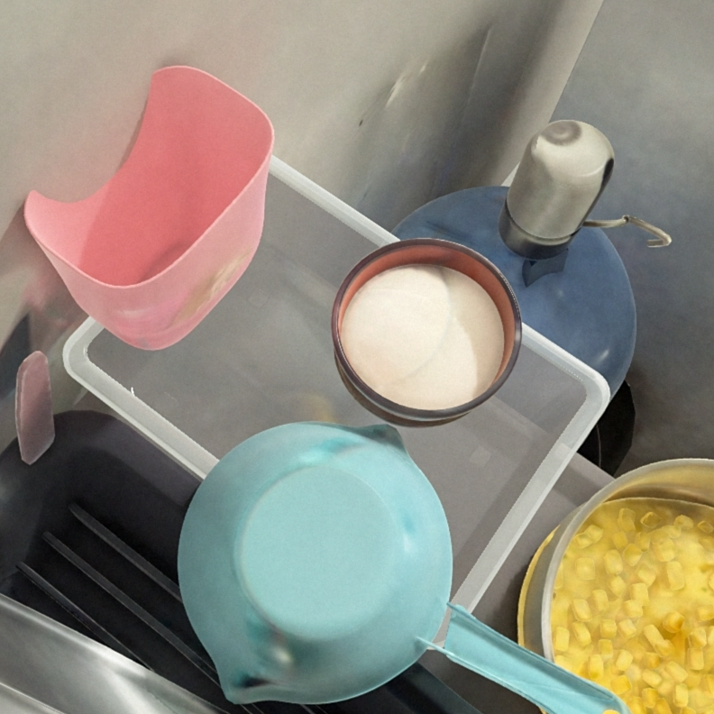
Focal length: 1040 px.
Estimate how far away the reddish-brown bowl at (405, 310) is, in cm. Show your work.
True size ≈ 11.8 cm
Edges: (359, 261), (493, 395)
Size in the image = sqrt((493 - 359)^2 + (395 - 261)^2) = 190 px
Distance from the camera = focal length * true size / size in the image = 1040 * 11.8 / 190 = 64.6 cm
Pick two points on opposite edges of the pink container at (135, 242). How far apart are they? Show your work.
True size ≈ 15.0 cm
Edges: (73, 297), (264, 112)
Size in the image = sqrt((264 - 73)^2 + (297 - 112)^2) = 266 px
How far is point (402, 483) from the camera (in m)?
0.582
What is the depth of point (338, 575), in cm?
54.5
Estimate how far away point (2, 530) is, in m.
0.663
